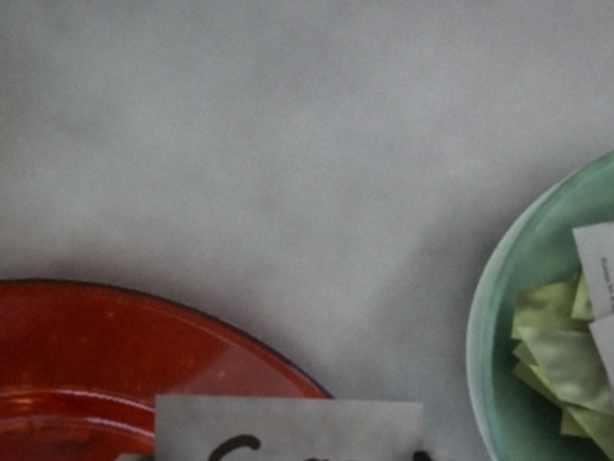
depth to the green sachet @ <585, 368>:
0.144 meters
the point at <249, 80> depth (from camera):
0.186 meters
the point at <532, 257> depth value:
0.172 meters
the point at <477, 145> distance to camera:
0.187 meters
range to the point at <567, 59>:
0.191 meters
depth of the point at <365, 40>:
0.189 meters
